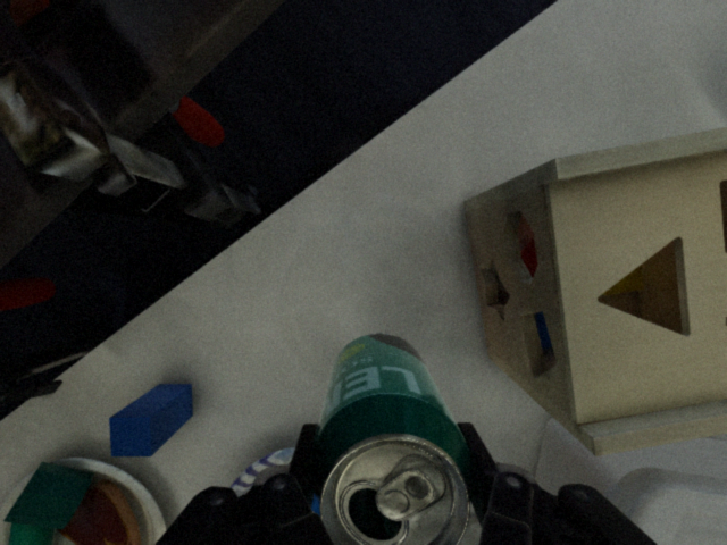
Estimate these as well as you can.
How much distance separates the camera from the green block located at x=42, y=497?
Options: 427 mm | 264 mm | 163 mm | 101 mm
264 mm
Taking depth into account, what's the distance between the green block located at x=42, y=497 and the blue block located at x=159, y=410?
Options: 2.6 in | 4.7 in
4.7 in
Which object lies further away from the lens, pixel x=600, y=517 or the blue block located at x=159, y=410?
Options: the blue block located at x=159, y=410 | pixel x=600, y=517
the blue block located at x=159, y=410
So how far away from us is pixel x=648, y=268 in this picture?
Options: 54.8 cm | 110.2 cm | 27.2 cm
27.2 cm
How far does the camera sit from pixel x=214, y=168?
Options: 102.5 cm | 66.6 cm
102.5 cm
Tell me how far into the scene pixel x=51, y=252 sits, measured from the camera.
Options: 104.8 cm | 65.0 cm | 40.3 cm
104.8 cm
